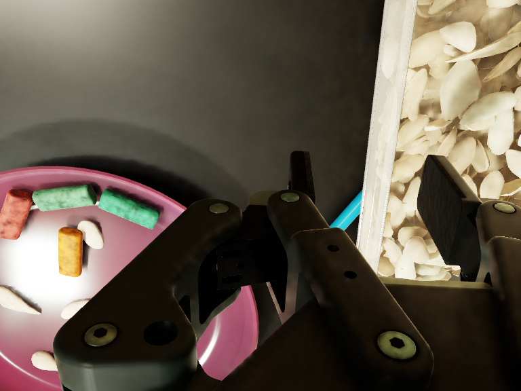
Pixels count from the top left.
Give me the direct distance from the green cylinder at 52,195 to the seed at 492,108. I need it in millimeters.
196 mm

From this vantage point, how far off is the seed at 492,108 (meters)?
0.178 m

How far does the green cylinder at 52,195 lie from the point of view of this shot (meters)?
0.226 m

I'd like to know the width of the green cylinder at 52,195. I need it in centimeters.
1.1 cm

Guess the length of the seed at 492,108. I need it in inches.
0.8 in

